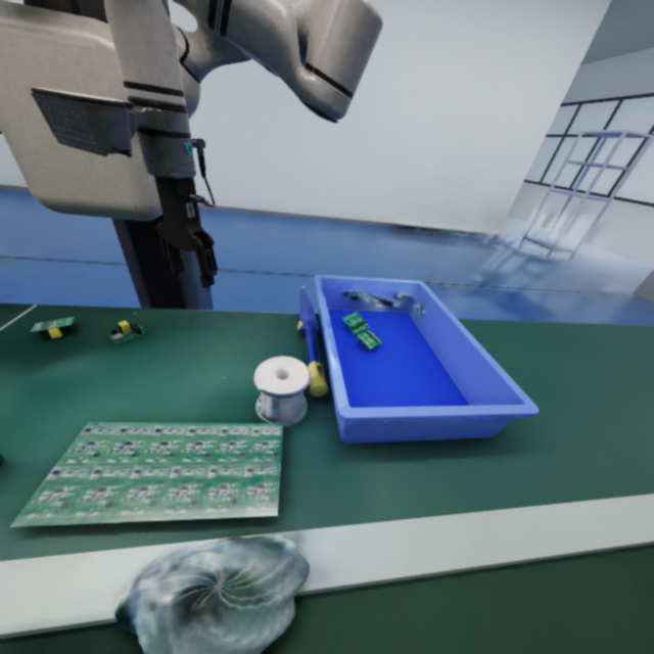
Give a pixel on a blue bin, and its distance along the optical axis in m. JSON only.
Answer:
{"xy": [430, 349], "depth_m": 0.515}

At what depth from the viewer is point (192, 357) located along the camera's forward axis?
1.400 feet

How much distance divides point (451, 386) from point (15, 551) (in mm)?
523

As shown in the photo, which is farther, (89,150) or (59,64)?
(59,64)

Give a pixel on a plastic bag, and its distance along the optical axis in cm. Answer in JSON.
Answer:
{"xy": [207, 580], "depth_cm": 20.4}

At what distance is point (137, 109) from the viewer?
0.270m

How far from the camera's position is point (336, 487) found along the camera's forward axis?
291mm

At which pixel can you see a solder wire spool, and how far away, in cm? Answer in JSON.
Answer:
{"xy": [271, 381], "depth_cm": 32.2}

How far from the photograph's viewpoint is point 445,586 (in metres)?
0.244

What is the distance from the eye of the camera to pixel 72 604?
0.658 feet

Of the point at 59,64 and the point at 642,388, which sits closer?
the point at 59,64

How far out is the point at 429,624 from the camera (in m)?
0.223

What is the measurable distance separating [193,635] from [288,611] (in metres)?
0.068

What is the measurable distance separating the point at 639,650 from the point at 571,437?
0.714 feet

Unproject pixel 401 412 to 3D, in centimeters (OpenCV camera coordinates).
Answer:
(8.2, 9.4, 29.0)

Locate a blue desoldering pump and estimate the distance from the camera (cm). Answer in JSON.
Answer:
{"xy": [316, 383], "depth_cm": 36.4}

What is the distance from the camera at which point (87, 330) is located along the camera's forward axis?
0.447 m

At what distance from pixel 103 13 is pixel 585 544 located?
1023 millimetres

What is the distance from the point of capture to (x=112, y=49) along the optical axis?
1.205ft

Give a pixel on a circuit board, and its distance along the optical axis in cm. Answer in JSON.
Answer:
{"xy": [59, 328], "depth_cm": 42.2}

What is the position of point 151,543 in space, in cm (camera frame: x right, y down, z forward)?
(-15.7, 19.3, 23.5)
